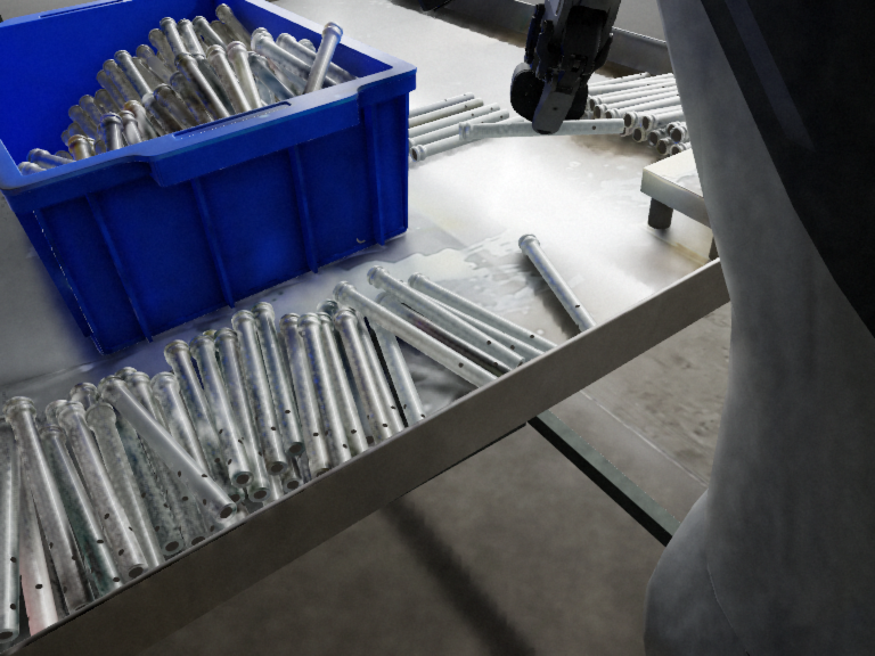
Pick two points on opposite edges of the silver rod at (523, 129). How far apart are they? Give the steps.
Actual size: about 12.7 cm
Opposite edges: (459, 131), (624, 127)
Size in pixels = sqrt((624 - 459)^2 + (131 - 127)^2) = 165 px
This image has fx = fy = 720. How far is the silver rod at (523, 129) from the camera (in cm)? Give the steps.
Depth = focal length * actual size / size in pixels = 720 * 12.7 / 165 = 55.4 cm
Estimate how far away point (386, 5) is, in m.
1.10
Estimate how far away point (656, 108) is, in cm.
69.2
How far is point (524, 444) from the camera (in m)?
1.55
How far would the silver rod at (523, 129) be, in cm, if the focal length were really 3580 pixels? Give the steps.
Depth = focal length * actual size / size in pixels = 3580 * 12.7 / 165 = 275.6 cm
